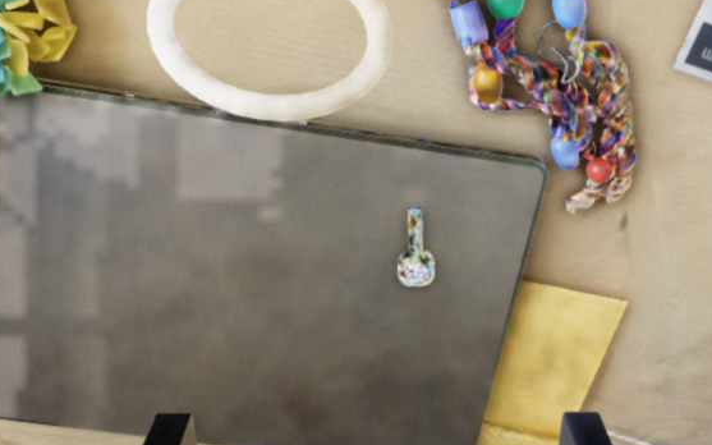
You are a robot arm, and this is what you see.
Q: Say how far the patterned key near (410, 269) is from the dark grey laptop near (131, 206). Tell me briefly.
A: Straight line: 17.9 cm.
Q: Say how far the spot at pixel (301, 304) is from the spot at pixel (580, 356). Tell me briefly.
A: Straight line: 19.9 cm.
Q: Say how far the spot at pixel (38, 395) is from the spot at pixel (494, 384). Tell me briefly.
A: Straight line: 31.9 cm.
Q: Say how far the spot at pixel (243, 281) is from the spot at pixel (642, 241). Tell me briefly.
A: Straight line: 26.2 cm.
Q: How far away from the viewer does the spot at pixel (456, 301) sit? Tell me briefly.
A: Roughly 48.7 cm from the viewpoint.
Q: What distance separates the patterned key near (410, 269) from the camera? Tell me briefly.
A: About 47.5 cm from the camera.
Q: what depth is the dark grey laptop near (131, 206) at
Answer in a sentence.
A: It's 46.7 cm away.
